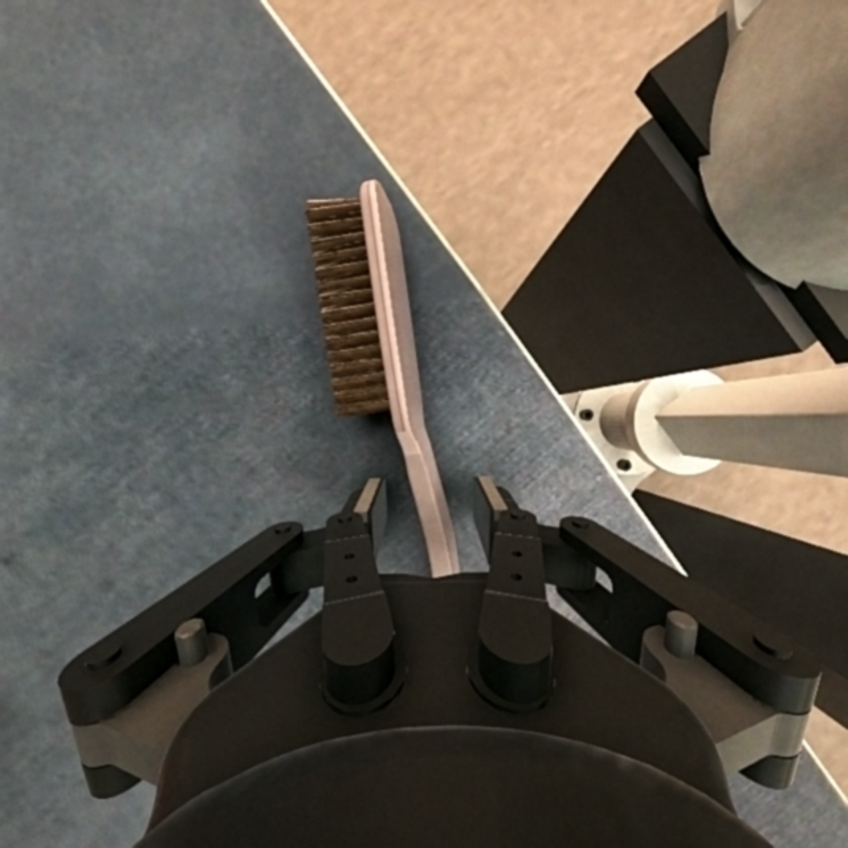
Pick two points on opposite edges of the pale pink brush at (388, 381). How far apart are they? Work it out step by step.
Real size ≈ 3.6 cm
Opposite edges: (339, 390), (418, 376)
Size in pixels = √((418 - 339)² + (390 - 376)²) = 80 px
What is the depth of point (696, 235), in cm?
17.6
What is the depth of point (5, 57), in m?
0.16
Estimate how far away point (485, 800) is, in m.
0.02
